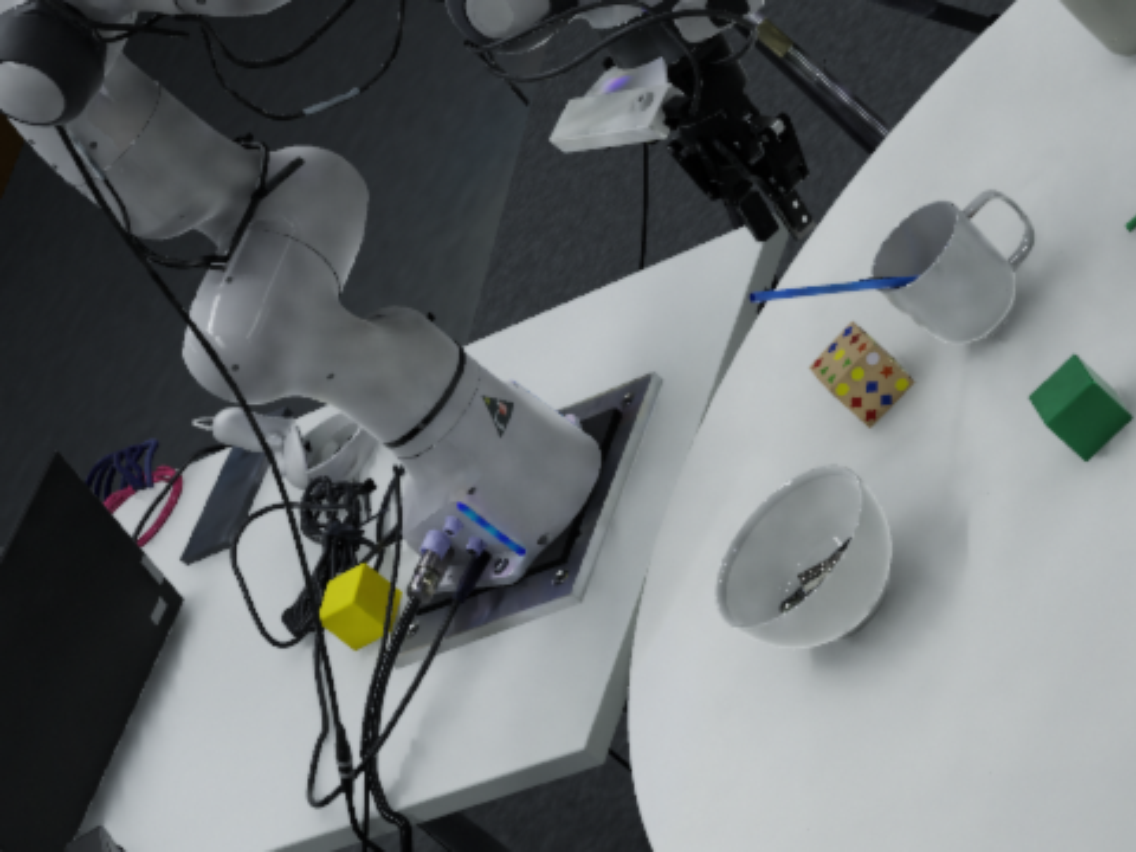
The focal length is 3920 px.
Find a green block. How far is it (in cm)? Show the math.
Pixel: (1073, 401)
Edge pixels: (1048, 376), (1111, 439)
Apparent size = √((1111 − 1048)² + (439 − 376)²) = 89 px
Real size ≈ 6.9 cm
Distance from the camera = focal length × real size / apparent size = 3920 × 6.9 / 89 = 303.9 cm
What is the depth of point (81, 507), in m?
3.827
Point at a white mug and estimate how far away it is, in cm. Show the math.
Pixel: (966, 275)
Edge pixels: (914, 321), (1007, 196)
Apparent size = √((1007 − 914)² + (321 − 196)²) = 156 px
Real size ≈ 12.5 cm
Distance from the camera = focal length × real size / apparent size = 3920 × 12.5 / 156 = 314.1 cm
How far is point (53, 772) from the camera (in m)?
3.772
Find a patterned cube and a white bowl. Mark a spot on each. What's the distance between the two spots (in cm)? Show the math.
Patterned cube: pixel (846, 375), depth ≈ 319.0 cm
White bowl: pixel (801, 512), depth ≈ 310.2 cm
Difference across the image ≈ 11.6 cm
Depth difference = 319.0 − 310.2 = 8.8 cm
Straight-line distance = √(difference across the image² + depth difference²) = √(11.6² + 8.8²) = 14.6 cm
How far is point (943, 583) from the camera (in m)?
3.002
